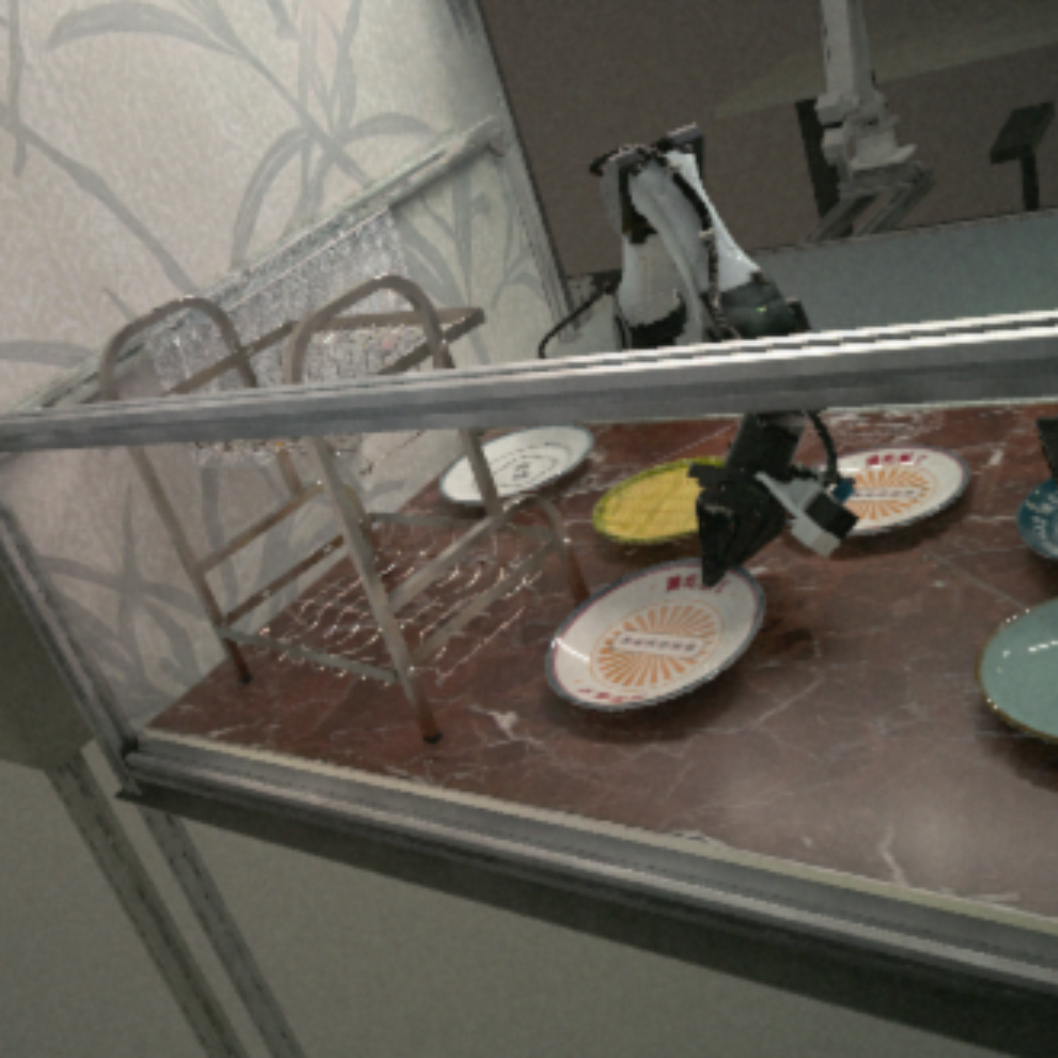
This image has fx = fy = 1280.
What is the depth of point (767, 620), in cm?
115.7
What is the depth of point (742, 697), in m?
1.07
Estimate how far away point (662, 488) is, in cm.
144.4
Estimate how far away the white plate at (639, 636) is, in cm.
112.6
